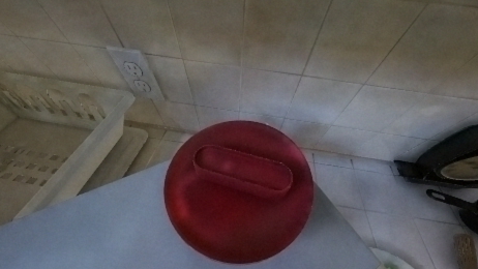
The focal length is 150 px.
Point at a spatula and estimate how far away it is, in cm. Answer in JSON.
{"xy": [464, 263], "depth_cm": 30.5}
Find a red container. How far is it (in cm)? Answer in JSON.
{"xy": [256, 202], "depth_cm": 11.6}
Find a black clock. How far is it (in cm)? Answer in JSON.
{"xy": [445, 168], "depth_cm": 35.2}
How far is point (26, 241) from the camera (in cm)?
14.0
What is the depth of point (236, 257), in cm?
9.5
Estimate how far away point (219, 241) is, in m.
0.101
